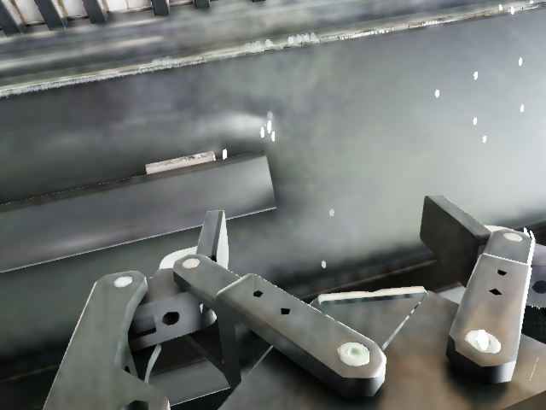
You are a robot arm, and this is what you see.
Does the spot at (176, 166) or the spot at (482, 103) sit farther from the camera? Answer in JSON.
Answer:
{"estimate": "spot at (482, 103)"}
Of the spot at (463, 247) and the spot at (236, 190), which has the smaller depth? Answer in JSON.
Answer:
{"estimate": "spot at (463, 247)"}
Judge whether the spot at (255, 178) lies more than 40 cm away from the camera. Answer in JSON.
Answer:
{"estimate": false}
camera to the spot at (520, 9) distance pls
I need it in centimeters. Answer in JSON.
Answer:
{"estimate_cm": 25.7}
